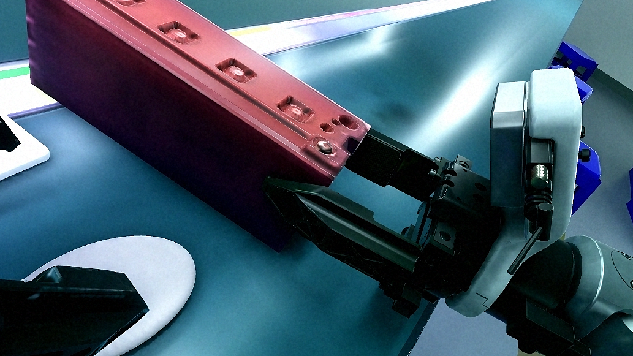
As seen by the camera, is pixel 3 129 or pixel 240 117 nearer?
pixel 3 129

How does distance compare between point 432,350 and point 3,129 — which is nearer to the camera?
point 3,129

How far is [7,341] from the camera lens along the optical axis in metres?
0.068

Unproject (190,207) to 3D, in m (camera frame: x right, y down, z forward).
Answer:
(-0.068, 0.016, 0.216)

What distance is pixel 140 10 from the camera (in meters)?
0.203

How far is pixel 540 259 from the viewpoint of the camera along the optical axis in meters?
0.174

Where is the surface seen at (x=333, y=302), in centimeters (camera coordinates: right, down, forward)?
(0.9, 6.6, 21.1)

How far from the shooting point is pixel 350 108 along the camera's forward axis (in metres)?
0.364

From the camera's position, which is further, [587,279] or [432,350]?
[432,350]

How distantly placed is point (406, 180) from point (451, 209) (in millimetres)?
63

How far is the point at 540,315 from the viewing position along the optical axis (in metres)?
0.167

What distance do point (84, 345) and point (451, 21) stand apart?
823 mm

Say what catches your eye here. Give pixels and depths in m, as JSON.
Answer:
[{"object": "red rectangular housing", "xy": [146, 84], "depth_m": 0.195}]

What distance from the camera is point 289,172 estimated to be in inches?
7.34

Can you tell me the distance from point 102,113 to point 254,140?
0.095 m

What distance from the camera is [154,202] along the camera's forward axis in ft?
0.686

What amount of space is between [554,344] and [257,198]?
147 millimetres

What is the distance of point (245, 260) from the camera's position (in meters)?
0.207
